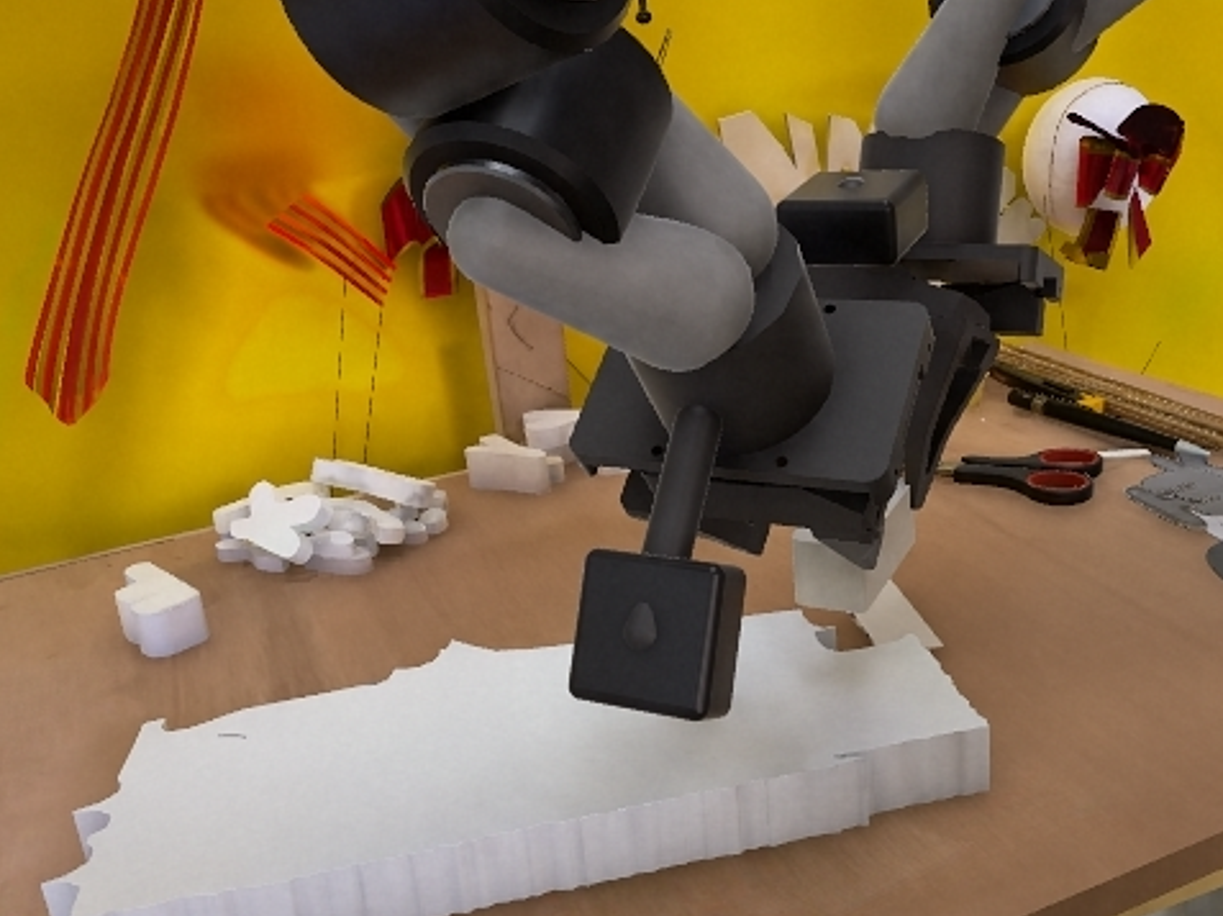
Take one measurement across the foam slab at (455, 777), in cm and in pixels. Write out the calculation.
Actual size ≈ 30.9 cm
Endpoints: (85, 859), (943, 670)
Size in the image = √((943 − 85)² + (859 − 670)²) = 879 px
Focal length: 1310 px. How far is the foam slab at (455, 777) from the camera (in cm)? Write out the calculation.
Depth = focal length × actual size ÷ size in the image = 1310 × 30.9 ÷ 879 = 46.1 cm
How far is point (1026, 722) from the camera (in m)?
0.507
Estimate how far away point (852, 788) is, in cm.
44.9
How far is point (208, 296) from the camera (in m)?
0.800
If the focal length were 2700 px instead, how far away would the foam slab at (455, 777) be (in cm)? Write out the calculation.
Depth = focal length × actual size ÷ size in the image = 2700 × 30.9 ÷ 879 = 94.9 cm
